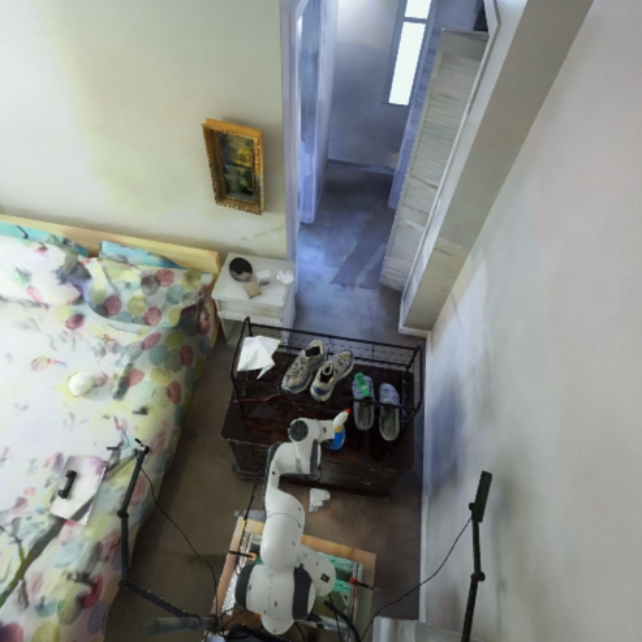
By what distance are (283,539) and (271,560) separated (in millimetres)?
56

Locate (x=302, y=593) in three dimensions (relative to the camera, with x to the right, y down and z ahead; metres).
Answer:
(-0.050, 0.698, 1.225)

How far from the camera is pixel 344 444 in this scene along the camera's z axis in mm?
2115

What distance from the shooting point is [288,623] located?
1.295m

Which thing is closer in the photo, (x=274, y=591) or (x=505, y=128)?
(x=274, y=591)

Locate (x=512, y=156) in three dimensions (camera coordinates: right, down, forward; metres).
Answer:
(0.880, -0.757, 1.908)

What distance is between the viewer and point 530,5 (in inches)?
54.33

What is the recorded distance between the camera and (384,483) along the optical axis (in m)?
2.436

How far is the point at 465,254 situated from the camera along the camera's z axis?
2.512m

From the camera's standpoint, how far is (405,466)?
207.8 centimetres

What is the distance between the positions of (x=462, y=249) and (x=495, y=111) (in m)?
0.885

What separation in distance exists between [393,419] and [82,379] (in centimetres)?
171.5

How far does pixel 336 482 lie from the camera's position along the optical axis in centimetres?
257.8

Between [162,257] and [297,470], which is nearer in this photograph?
[297,470]

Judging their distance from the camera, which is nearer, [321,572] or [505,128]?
[321,572]

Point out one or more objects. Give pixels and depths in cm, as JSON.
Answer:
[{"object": "black metal rack", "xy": [421, 383], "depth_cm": 183.8}, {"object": "white paper towel", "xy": [251, 353], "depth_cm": 194.5}]

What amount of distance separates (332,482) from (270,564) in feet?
4.525

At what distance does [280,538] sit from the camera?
126.2 cm
